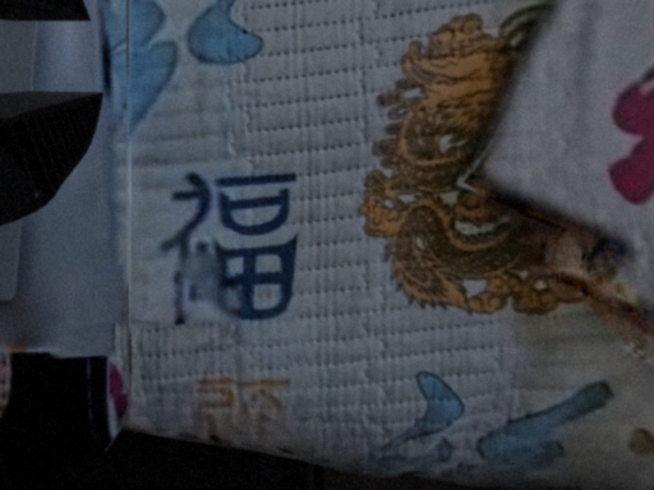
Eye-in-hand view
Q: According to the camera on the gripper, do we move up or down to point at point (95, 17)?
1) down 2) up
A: 2
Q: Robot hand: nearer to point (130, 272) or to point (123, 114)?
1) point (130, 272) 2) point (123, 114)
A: 2
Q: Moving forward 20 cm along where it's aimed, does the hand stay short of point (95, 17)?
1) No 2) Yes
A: 1
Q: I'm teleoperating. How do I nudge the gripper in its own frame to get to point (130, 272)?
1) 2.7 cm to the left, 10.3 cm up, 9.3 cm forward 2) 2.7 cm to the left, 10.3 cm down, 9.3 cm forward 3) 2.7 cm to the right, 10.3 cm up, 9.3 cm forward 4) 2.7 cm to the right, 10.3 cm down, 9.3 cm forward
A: 2
